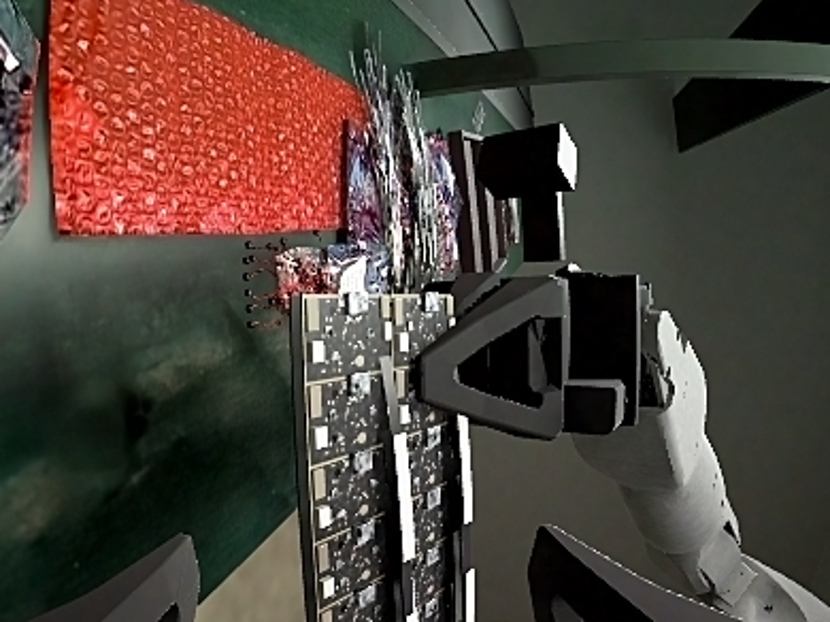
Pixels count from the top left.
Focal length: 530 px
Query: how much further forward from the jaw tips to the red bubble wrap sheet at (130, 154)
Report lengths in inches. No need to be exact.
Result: Around 6 in
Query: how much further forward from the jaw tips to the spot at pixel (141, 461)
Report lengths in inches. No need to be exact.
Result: Around 5 in
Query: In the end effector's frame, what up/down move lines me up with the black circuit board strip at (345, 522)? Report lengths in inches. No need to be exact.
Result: 1 in down
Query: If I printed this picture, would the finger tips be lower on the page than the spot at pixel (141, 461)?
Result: Yes
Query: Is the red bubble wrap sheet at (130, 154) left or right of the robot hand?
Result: Left
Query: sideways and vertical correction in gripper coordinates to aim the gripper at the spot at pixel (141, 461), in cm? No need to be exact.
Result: 11 cm left, 7 cm down
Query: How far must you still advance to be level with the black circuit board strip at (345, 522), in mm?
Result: Around 39 mm
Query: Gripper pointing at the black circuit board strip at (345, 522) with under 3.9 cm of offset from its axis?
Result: Yes
